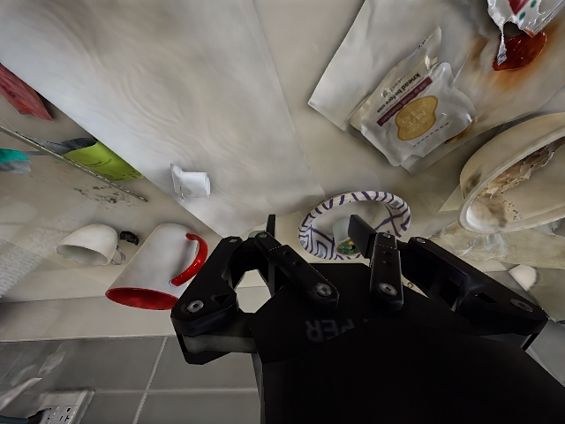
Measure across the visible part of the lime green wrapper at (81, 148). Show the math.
Real size ≈ 2.9 cm
Opposite edges: (75, 162), (87, 137)
Apparent size = √((87 - 75)² + (162 - 137)²) = 28 px
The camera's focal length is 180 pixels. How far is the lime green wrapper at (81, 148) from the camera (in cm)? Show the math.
Depth = focal length · real size / apparent size = 180 · 2.9 / 28 = 18.6 cm
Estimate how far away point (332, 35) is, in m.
0.132
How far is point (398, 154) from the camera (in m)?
0.191
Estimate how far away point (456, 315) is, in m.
0.068
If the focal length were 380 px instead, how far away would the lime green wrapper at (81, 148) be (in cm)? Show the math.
Depth = focal length · real size / apparent size = 380 · 2.9 / 28 = 39.4 cm
